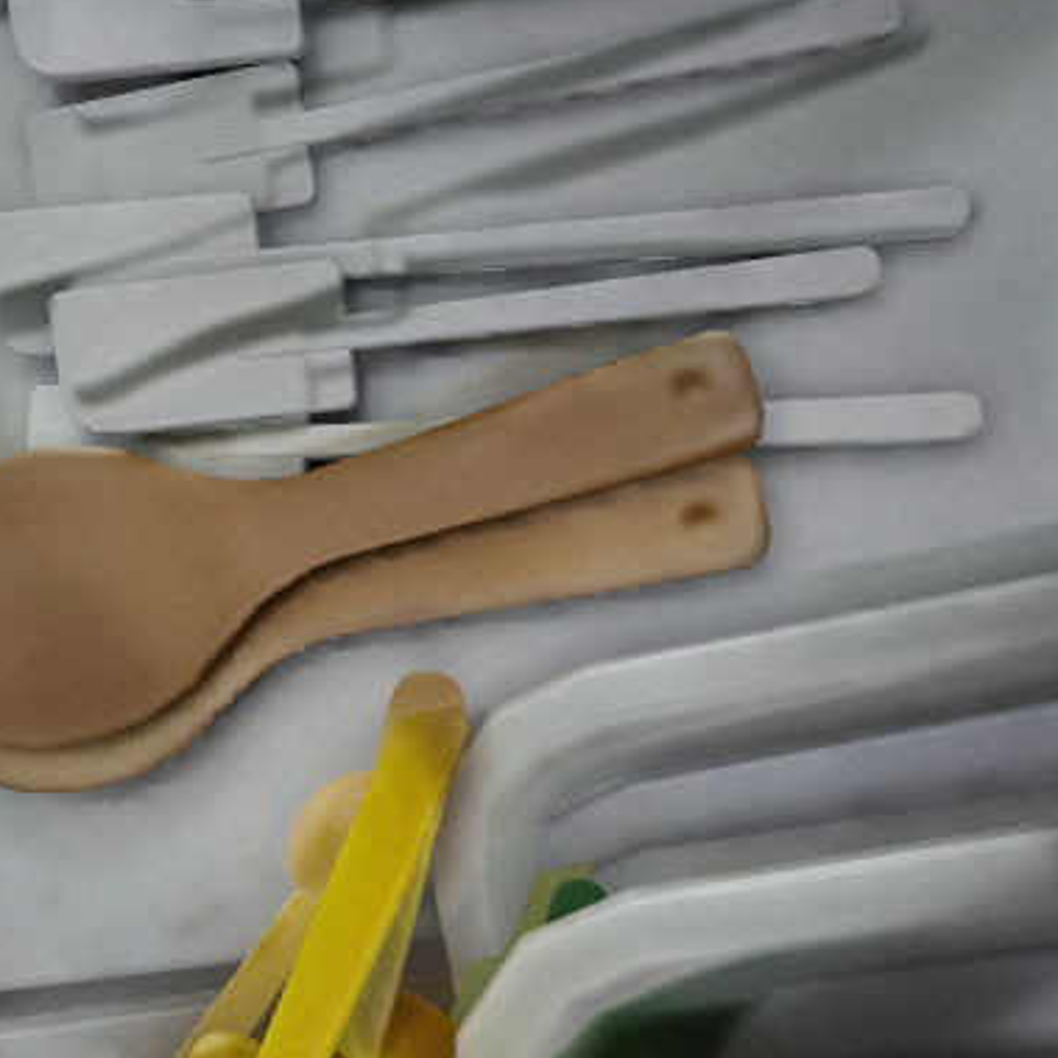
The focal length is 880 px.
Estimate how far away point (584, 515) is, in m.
0.223
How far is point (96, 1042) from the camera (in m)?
0.247
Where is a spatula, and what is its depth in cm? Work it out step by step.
Pixel: (196, 375)
Endpoints: (59, 367), (879, 270)
Span in pixels = sqrt((879 - 59)^2 + (367 - 270)^2) = 826 px
Real span ≈ 20.8 cm
Depth = focal length * real span / span in pixels = 880 * 20.8 / 826 = 22.2 cm
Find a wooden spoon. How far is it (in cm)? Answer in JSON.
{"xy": [57, 548], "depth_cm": 22.6}
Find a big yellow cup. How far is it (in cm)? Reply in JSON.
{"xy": [325, 956], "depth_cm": 17.7}
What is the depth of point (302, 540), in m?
0.219
